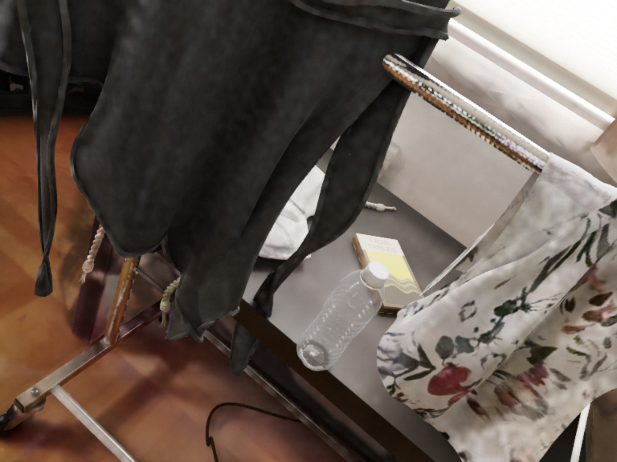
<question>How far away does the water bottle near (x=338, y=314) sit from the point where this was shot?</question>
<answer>Approximately 58.0cm</answer>
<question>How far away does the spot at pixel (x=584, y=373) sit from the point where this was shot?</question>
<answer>Approximately 42.2cm</answer>
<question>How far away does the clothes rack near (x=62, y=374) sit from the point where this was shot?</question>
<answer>Approximately 83.2cm</answer>
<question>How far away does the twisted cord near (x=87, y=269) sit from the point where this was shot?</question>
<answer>Approximately 76.8cm</answer>
